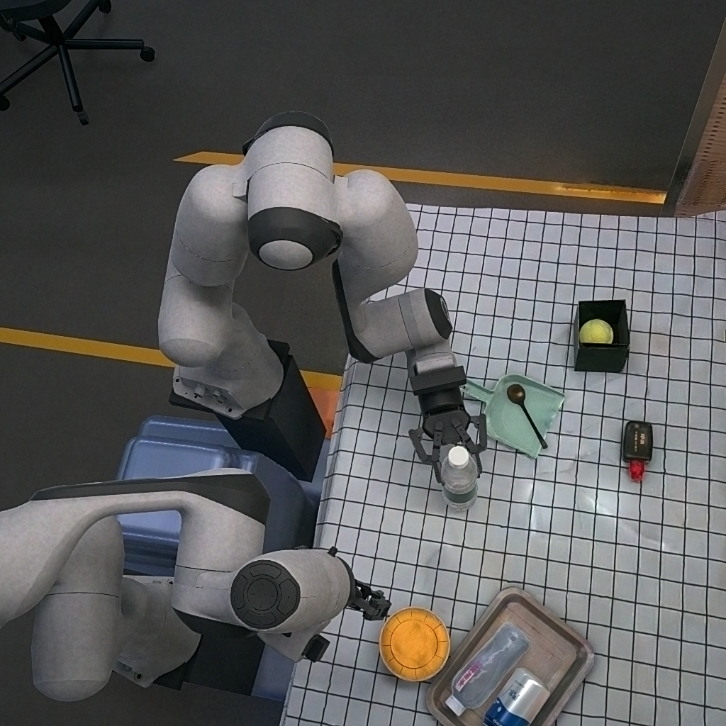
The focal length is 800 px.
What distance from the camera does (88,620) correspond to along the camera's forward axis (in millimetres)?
1047

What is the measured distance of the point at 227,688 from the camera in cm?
159.7

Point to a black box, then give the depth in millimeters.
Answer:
(608, 362), 1488 millimeters

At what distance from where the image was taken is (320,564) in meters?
0.89

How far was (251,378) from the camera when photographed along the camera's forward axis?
1492 mm

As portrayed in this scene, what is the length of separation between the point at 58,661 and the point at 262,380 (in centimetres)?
64.3

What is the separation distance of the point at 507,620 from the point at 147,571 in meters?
0.74

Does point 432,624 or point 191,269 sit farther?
point 432,624

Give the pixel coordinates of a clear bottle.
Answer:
[464, 482]

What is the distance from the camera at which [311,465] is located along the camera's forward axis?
192.9 cm

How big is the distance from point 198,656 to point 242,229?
0.78 m

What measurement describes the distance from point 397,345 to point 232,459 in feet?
1.40

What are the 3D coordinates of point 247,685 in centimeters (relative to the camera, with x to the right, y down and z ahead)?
(-25.0, 70.1, 173.0)

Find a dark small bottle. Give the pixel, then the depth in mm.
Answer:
(634,447), 1429 mm

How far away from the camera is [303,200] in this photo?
3.222 feet

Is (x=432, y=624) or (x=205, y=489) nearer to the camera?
(x=205, y=489)

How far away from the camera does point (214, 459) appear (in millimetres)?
1513

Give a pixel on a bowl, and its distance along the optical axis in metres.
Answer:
(432, 614), 1.324 metres

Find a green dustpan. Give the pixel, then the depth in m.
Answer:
(542, 398), 1.515 m

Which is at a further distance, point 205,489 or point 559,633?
point 559,633

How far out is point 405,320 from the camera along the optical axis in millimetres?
1313

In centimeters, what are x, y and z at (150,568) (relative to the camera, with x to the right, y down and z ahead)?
(-42.4, 41.1, 159.1)
